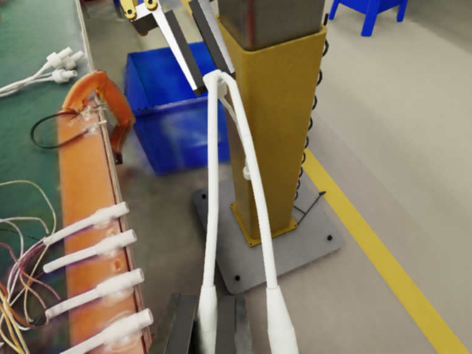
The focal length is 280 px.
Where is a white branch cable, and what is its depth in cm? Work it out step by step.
Pixel: (211, 115)
Edges: (209, 286), (215, 72)
Size in pixels = √((215 - 209)² + (286 - 72)²) = 214 px
True size ≈ 11.0 cm
Distance = focal length · true size / size in pixels = 280 · 11.0 / 214 = 14.4 cm
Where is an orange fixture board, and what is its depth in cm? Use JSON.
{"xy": [92, 298], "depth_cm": 24.0}
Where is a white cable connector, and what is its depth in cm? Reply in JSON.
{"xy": [281, 318], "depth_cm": 12.5}
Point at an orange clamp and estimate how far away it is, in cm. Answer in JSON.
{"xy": [69, 105], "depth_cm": 38.7}
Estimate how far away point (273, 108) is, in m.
0.56
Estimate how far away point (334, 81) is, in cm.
160.5
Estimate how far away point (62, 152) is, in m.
0.35
